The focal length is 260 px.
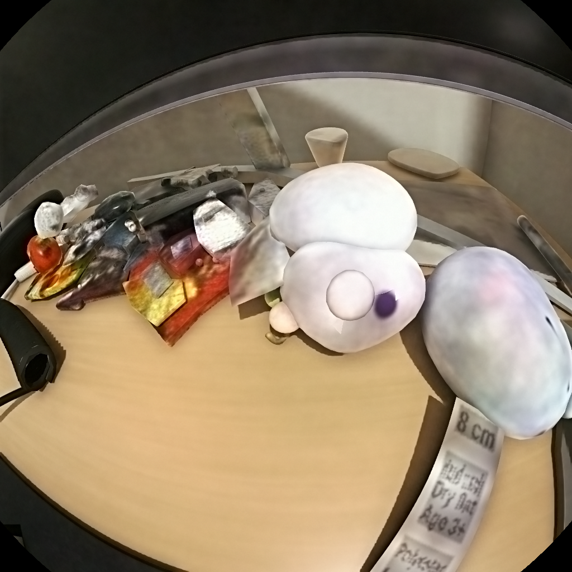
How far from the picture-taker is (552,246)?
12.3 cm

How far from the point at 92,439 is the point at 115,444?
14 millimetres

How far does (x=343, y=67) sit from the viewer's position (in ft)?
0.20

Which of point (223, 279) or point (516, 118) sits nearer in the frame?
point (223, 279)

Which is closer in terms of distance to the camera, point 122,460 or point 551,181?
point 122,460

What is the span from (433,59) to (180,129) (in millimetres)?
400

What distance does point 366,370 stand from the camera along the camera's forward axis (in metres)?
0.09

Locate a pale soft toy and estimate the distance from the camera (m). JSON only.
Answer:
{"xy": [477, 351], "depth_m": 0.055}

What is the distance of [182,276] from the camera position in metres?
0.13

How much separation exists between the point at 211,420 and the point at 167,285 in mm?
72

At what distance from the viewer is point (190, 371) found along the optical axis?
94 millimetres

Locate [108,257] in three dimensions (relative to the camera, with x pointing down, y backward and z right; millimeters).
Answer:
(-21, -154, -129)

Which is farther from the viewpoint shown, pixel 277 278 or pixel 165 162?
pixel 165 162

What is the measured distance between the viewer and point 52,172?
353mm

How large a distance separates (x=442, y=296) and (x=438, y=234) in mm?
83

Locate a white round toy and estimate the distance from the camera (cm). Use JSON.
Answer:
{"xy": [357, 225], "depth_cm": 7.4}

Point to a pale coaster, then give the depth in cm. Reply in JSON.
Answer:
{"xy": [443, 165], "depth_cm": 23.7}

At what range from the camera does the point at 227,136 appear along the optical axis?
343 mm

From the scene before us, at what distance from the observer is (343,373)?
3.44 inches

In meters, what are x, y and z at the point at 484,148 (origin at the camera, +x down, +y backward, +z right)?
(-0.242, -0.308, 0.350)
